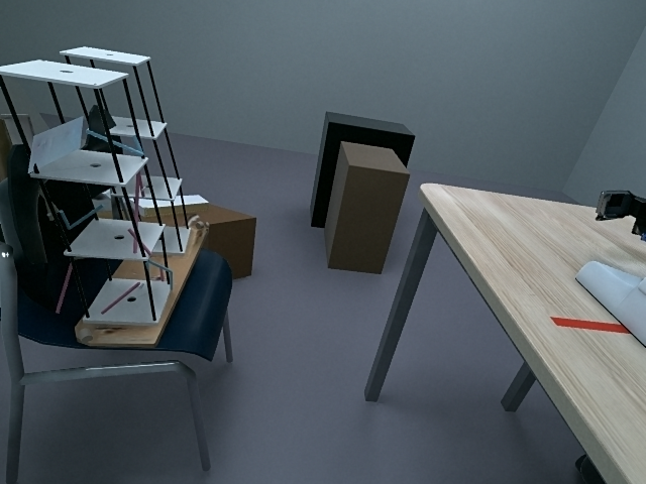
1. Tell me the distance between the camera and point (352, 276). I need it in cm.
190 centimetres
2. Tell me the distance between the camera and point (495, 405). I need it in cm.
134 centimetres
3. Tell me the distance between the camera and point (450, 433). I need it in cm.
121 centimetres
4. Tell me the distance between the camera and point (466, 388). I need it in cm.
138 centimetres
5. Tell me the distance between the camera and point (61, 356). I need it in cm.
121 centimetres
